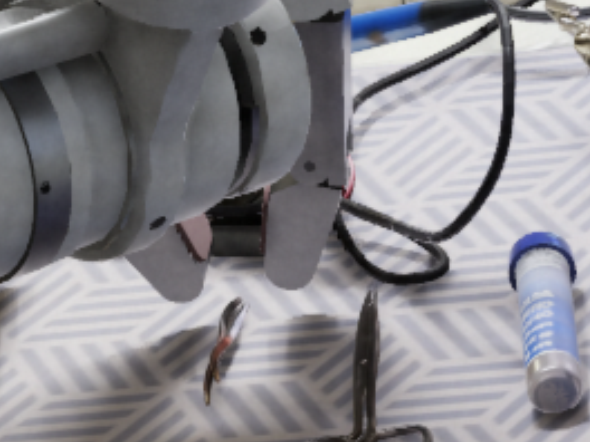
The black cord at (508, 72) and the blue solder wire tube at (548, 342) sit about 0.1 m from each other.
The black cord at (508, 72) appears at a camera distance of 1.6 m.
The camera sees the blue solder wire tube at (548, 342) at a depth of 1.5 m.
